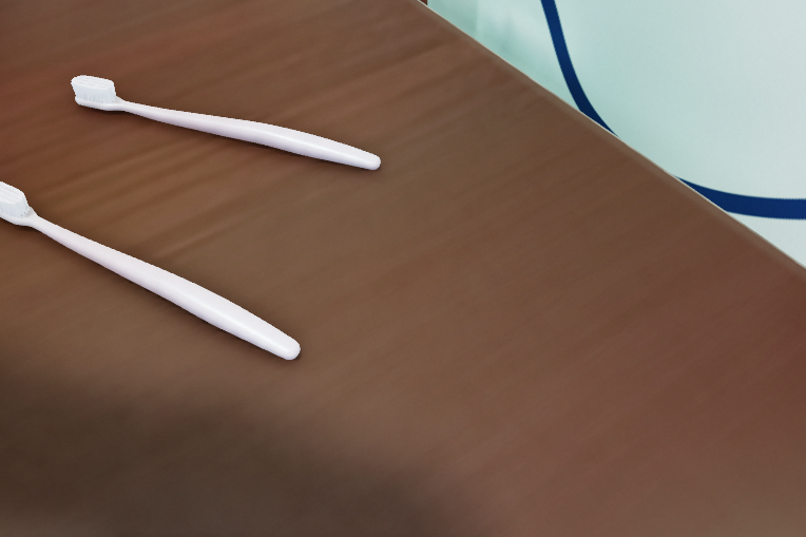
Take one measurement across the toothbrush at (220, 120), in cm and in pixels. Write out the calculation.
True size: about 18.0 cm
Edge pixels: (72, 87), (377, 156)
Apparent size = sqrt((377 - 72)^2 + (156 - 87)^2) = 313 px
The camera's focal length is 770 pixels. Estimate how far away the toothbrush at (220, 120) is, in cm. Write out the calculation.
Depth = focal length * true size / apparent size = 770 * 18.0 / 313 = 44.3 cm
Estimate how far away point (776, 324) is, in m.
0.327
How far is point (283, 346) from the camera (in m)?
0.320
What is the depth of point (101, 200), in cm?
39.3
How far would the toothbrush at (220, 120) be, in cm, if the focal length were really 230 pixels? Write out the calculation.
Depth = focal length * true size / apparent size = 230 * 18.0 / 313 = 13.2 cm
